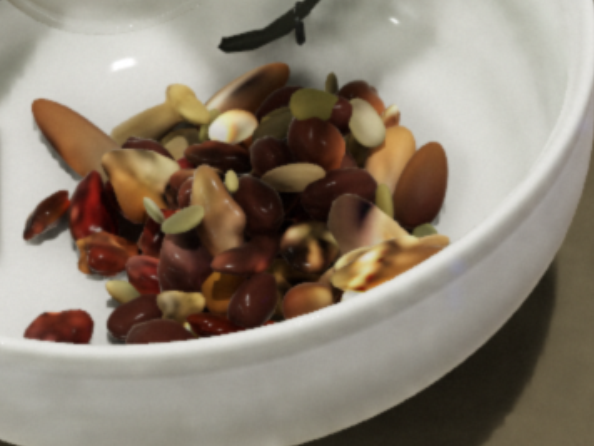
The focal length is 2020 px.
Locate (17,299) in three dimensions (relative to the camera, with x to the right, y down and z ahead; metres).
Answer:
(-0.058, 0.016, 0.423)

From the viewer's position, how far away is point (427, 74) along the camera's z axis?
44.7 cm

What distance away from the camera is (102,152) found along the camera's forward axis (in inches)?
17.53

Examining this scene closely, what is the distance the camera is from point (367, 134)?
0.427 m

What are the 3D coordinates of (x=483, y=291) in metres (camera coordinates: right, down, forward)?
(0.033, 0.012, 0.355)

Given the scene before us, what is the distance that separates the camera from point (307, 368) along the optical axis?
342 mm

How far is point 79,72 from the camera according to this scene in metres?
0.463

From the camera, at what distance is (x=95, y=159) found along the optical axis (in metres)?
0.445

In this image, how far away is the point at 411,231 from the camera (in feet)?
1.397

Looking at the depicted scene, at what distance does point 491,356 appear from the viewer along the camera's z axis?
41.9 centimetres
